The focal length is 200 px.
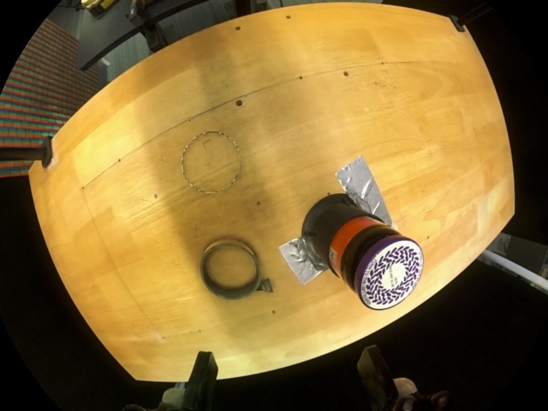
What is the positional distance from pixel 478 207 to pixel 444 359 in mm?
418

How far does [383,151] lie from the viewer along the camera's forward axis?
0.257m

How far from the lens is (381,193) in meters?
0.266

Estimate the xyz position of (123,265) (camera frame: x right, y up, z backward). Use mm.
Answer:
(-248, -99, -261)

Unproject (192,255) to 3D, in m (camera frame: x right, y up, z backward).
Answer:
(-0.114, -0.069, -0.264)

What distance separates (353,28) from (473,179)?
370 millimetres

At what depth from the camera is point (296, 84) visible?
237mm

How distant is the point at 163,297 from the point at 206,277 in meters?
0.101

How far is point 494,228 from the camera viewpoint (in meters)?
0.299

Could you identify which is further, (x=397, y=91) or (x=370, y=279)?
(x=397, y=91)

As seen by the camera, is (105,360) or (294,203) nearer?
(294,203)

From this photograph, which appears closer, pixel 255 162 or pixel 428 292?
pixel 255 162

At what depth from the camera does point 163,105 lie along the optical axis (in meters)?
0.231

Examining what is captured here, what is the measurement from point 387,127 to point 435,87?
0.533 ft

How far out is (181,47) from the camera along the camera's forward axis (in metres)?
0.217

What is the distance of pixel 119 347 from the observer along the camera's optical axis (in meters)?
0.289

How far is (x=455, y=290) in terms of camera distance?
499 mm

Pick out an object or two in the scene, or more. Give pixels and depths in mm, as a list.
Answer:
- tape roll (248, 291): 257 mm
- black jar holder (316, 228): 244 mm
